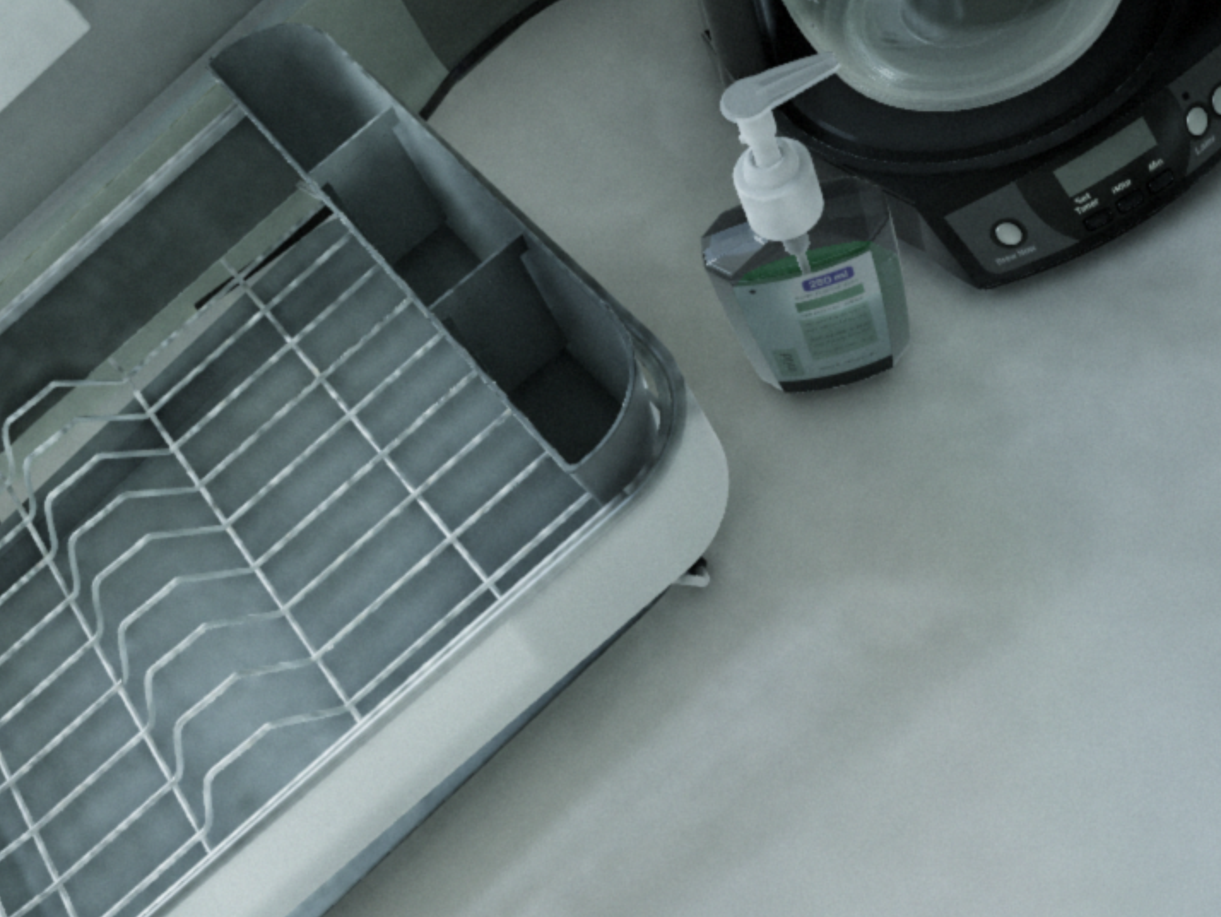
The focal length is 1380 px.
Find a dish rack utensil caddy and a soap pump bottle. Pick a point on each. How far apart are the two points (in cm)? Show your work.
Dish rack utensil caddy: at (469, 300), depth ≈ 54.3 cm
Soap pump bottle: at (806, 283), depth ≈ 54.4 cm
Offset across the image ≈ 13.3 cm
Depth offset = 54.4 − 54.3 = 0.1 cm
Distance = √(offset across the image² + depth offset²) = √(13.3² + 0.1²) = 13.3 cm
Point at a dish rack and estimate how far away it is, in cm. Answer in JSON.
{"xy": [147, 642], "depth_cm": 68.6}
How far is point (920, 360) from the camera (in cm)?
60.6
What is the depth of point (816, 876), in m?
0.534
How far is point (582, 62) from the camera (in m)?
0.760
